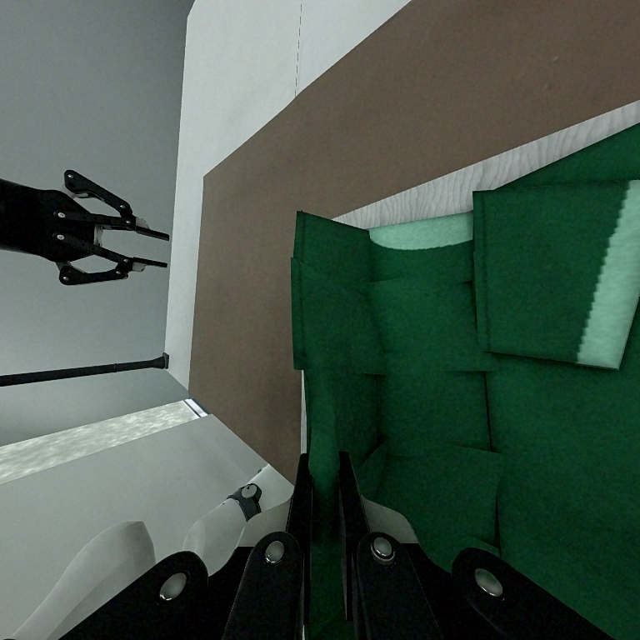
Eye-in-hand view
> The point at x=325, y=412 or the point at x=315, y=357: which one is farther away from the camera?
The point at x=315, y=357, I'd say.
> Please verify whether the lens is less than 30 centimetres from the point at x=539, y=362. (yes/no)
Yes
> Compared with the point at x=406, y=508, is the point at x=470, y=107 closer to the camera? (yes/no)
No
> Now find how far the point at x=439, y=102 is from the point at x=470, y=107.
approx 4.2 centimetres
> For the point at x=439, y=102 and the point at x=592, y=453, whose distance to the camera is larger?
That's the point at x=439, y=102.
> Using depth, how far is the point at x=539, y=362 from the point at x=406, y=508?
The distance is about 14.7 centimetres.
